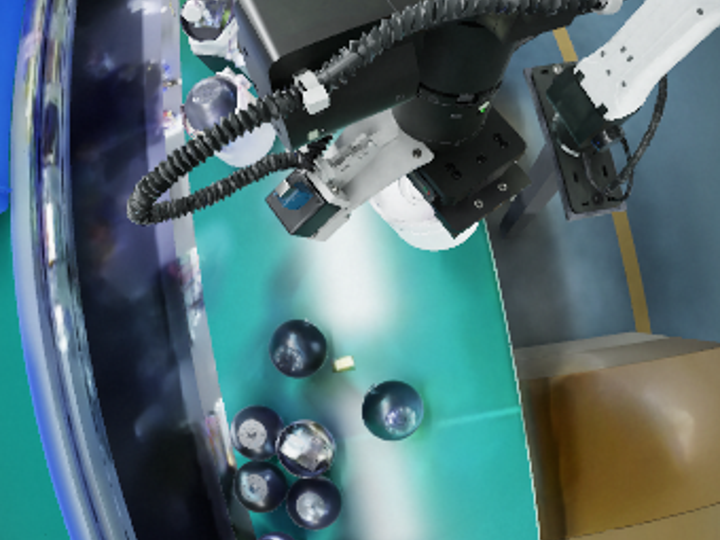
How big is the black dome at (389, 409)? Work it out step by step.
Physical size: about 7.0 cm
Edge pixels: (362, 409), (423, 409)
Size in pixels = 423 - 362 = 61 px
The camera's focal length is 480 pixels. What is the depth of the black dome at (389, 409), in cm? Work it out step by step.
Distance = focal length * physical size / size in pixels = 480 * 7.0 / 61 = 55.1 cm
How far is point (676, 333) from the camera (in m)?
1.223
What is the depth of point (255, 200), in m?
0.625
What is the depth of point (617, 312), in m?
1.254
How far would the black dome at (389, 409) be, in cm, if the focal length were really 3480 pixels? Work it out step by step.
Distance = focal length * physical size / size in pixels = 3480 * 7.0 / 61 = 399.3 cm
